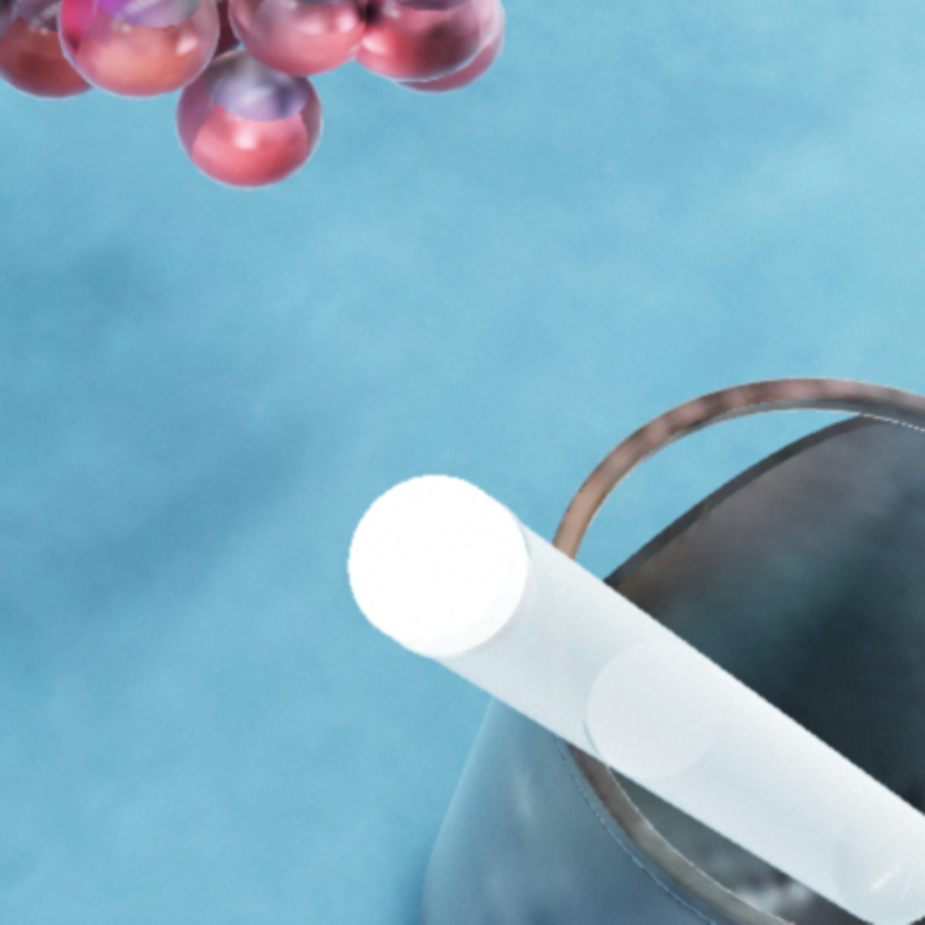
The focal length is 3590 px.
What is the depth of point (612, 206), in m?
0.628
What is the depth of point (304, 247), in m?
0.617
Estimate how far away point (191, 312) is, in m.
0.607
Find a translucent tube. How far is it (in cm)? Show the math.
Location: (672, 748)
Edge pixels: (658, 795), (730, 674)
Size in the image = √((730 − 658)² + (795 − 674)²) = 141 px
True size ≈ 1.8 cm
Depth = focal length × true size ÷ size in the image = 3590 × 1.8 ÷ 141 = 45.8 cm
